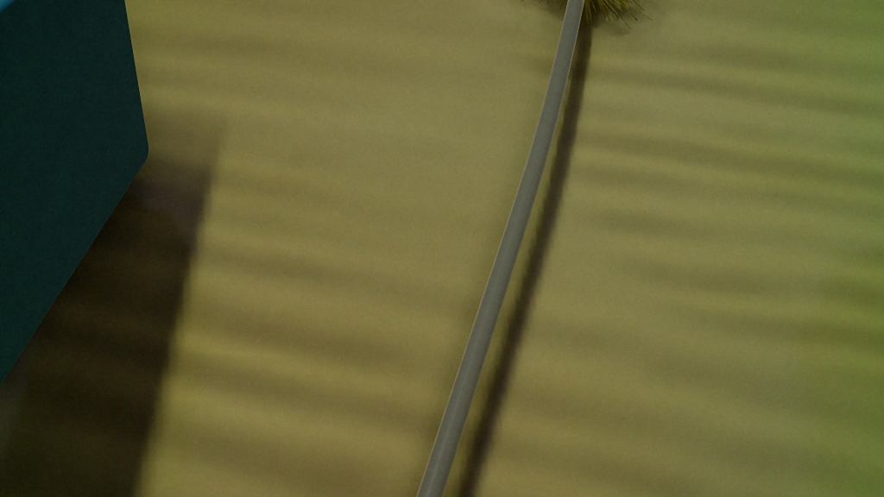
The horizontal offset in the image from the tool tip to pixel x=558, y=64 is 4 mm to the right.
Measured sideways from the fingers, the position of pixel x=552, y=84 is 3 mm to the right.
Along the tool axis, pixel x=566, y=19 sits beyond the tool tip by 17 mm.
The remaining forward travel before the fingers are even with pixel x=552, y=84 is 6 mm.
